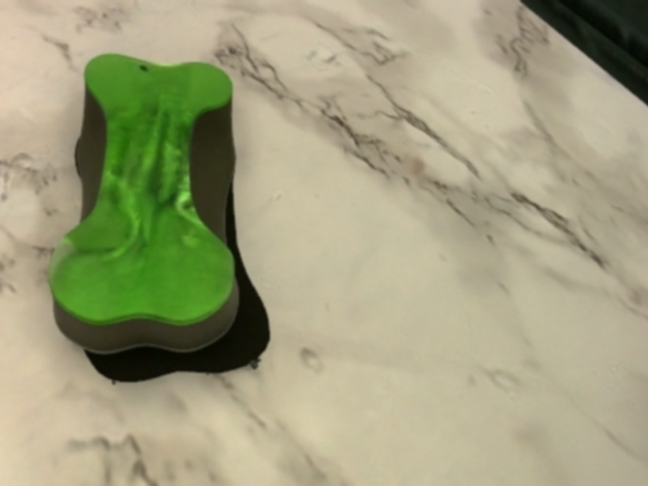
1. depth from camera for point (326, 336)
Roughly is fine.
Approximately 15 centimetres
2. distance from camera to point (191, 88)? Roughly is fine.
Approximately 16 centimetres
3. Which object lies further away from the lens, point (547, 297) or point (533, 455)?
Point (547, 297)
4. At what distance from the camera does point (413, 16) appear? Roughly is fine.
Approximately 23 centimetres
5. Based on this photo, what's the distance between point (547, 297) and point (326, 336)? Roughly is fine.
Approximately 6 centimetres
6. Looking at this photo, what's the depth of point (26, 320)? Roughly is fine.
Approximately 14 centimetres
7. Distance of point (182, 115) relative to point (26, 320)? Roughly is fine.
Approximately 6 centimetres
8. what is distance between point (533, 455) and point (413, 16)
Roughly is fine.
Approximately 15 centimetres
